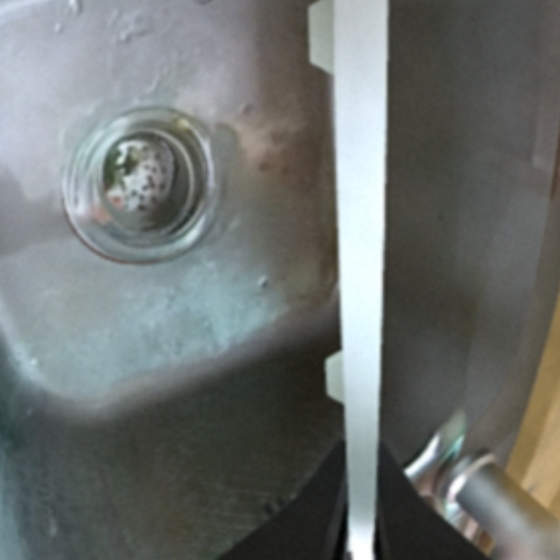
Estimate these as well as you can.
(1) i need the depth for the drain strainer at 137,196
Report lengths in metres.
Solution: The camera sees the drain strainer at 137,196 at a depth of 0.340 m.
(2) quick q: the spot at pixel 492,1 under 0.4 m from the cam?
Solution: Yes
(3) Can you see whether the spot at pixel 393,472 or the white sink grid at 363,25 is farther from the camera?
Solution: From the camera's viewpoint, the farther of the spot at pixel 393,472 and the white sink grid at 363,25 is the spot at pixel 393,472.
